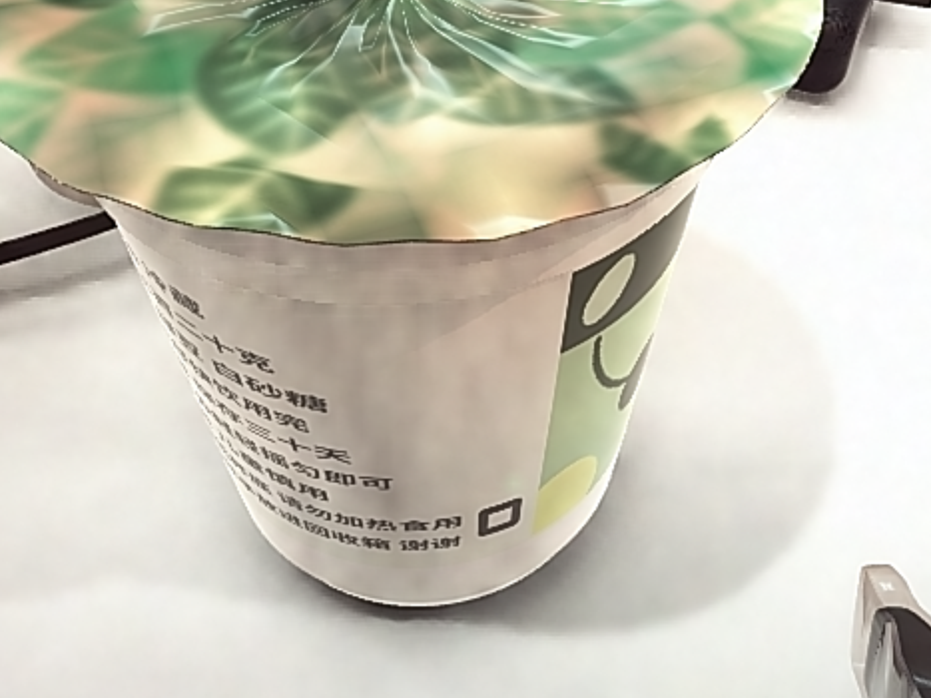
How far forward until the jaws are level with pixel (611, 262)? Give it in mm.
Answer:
29
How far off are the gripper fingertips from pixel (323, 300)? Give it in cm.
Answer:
3.2
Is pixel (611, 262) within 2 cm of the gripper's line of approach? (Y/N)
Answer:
N.
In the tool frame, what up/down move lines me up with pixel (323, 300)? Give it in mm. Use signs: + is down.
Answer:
-26
